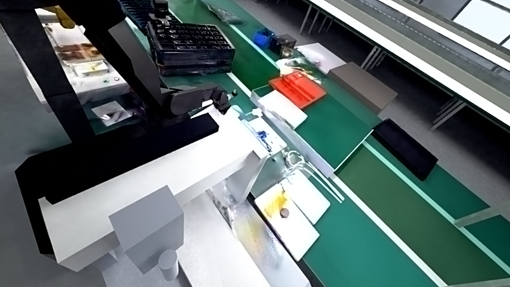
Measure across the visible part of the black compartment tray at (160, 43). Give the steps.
Actual span ≈ 46.7 cm
Edges: (151, 36), (226, 36)
Span in the image = 226 − 151 = 75 px
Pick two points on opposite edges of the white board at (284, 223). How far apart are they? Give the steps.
Actual span ≈ 15.2 cm
Edges: (275, 231), (301, 211)
Span in the image = √((301 − 275)² + (231 − 211)²) = 33 px
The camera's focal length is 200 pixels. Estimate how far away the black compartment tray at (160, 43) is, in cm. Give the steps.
Depth = focal length × actual span / span in the image = 200 × 46.7 / 75 = 124.5 cm
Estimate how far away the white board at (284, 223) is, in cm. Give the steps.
Depth = focal length × actual span / span in the image = 200 × 15.2 / 33 = 92.1 cm
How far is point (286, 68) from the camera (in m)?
1.787
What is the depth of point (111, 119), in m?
1.487
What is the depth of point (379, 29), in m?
0.533
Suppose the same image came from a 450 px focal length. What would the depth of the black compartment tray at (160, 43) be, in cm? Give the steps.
Depth = focal length × actual span / span in the image = 450 × 46.7 / 75 = 280.2 cm
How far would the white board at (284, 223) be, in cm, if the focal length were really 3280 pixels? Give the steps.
Depth = focal length × actual span / span in the image = 3280 × 15.2 / 33 = 1510.8 cm
